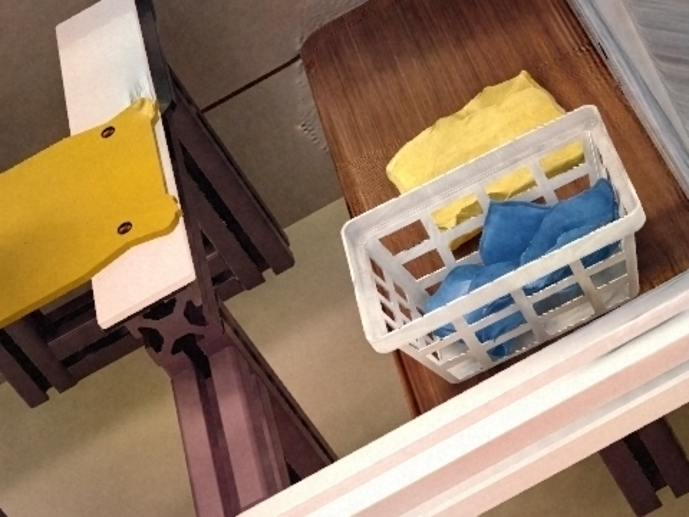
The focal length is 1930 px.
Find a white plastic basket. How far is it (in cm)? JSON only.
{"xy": [503, 161], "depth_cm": 99.3}
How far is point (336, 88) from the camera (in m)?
1.224
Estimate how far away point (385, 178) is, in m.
1.131
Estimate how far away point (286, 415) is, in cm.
105.8
